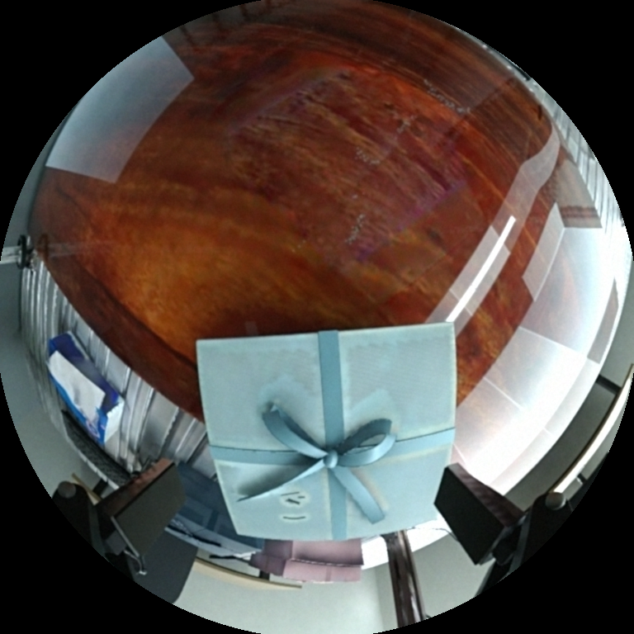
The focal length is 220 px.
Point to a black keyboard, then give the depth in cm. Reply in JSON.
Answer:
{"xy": [125, 475], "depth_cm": 22.6}

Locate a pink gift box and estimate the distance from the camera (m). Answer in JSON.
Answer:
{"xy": [267, 562], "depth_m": 0.192}

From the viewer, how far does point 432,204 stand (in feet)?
0.479

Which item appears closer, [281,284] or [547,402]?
[281,284]

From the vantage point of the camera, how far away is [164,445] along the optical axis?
0.226m

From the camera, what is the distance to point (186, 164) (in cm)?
13.6

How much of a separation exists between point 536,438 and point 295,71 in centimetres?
64.8

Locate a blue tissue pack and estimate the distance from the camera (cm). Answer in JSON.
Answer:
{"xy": [105, 409], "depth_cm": 16.0}

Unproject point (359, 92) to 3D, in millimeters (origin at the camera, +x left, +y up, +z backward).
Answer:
(-37, 196, -120)

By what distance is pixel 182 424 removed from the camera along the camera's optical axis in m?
0.199

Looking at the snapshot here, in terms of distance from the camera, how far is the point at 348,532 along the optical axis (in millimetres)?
99

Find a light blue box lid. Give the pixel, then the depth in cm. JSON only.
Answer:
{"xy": [390, 402], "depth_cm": 10.8}

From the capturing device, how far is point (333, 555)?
20.7 cm

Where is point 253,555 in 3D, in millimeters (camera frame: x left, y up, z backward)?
(121, -450, -230)

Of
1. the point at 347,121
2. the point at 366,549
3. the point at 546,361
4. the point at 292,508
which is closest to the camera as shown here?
the point at 292,508

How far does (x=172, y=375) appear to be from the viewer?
18.2 centimetres

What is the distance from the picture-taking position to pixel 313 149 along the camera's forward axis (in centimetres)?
13.7

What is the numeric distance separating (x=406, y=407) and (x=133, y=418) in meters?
0.321

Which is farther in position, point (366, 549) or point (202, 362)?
point (366, 549)

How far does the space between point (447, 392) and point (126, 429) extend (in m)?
0.388

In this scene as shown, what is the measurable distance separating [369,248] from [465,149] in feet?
0.476
